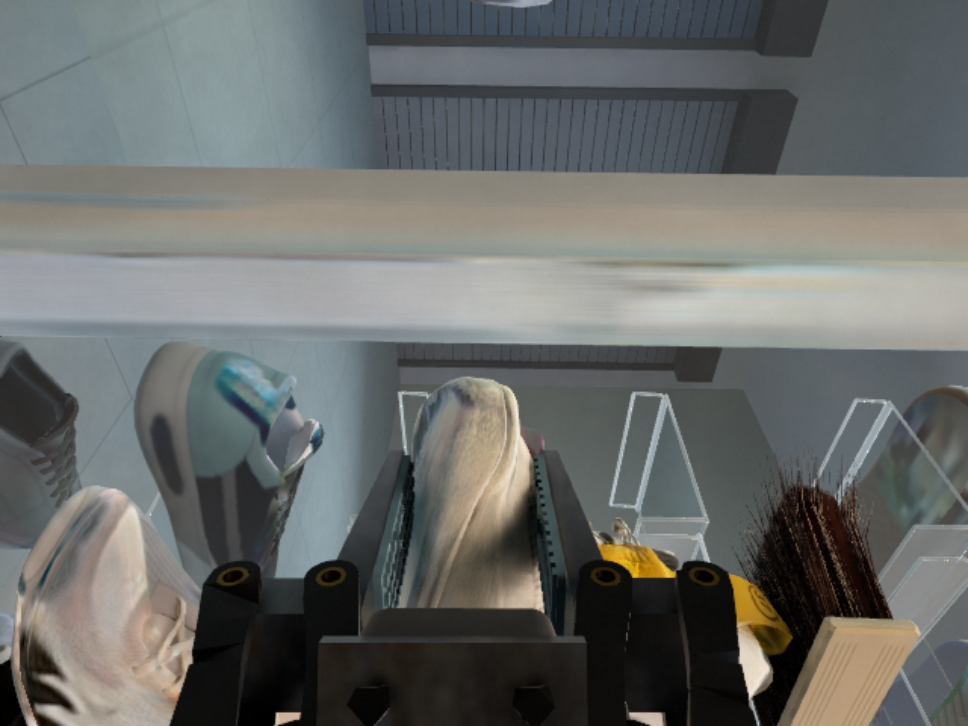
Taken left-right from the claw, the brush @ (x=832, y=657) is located thirteen centimetres right.
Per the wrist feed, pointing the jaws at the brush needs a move down.
